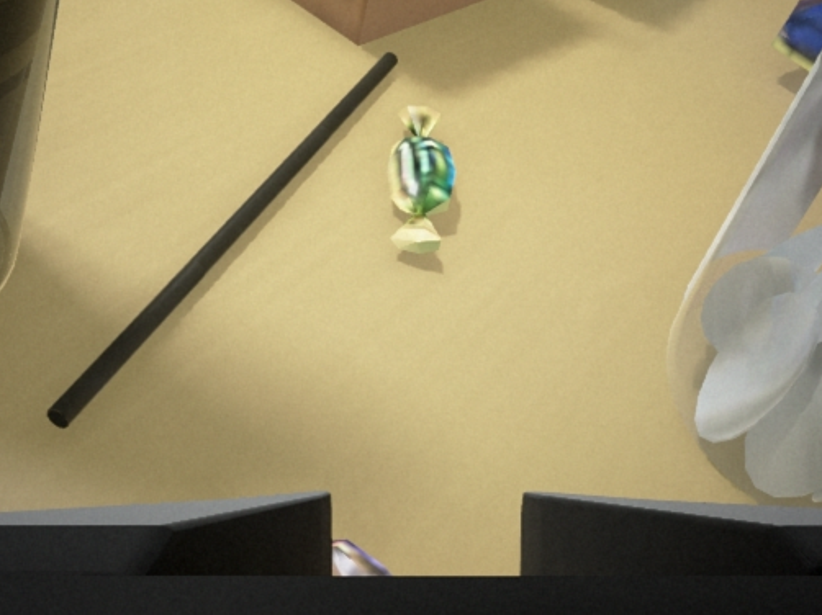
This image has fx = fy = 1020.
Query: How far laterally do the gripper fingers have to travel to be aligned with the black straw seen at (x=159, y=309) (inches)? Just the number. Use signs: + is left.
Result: 2.5
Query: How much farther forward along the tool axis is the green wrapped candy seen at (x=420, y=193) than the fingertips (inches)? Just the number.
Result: 7.6
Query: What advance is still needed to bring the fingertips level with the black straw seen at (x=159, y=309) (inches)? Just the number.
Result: 5.4
